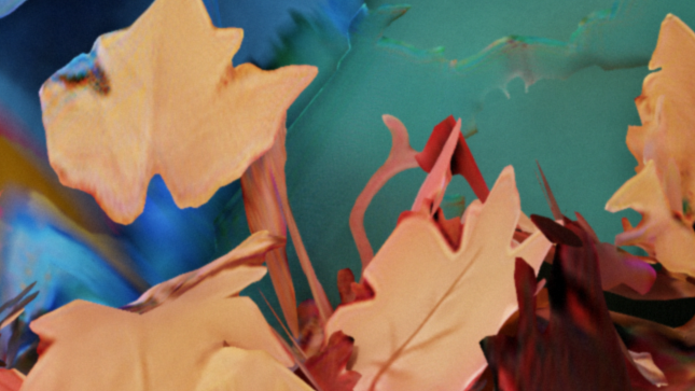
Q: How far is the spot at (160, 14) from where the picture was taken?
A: About 637 mm
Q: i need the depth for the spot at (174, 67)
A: About 629 mm
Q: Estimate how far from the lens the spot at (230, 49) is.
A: About 625 mm
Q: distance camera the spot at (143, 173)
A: About 622 mm
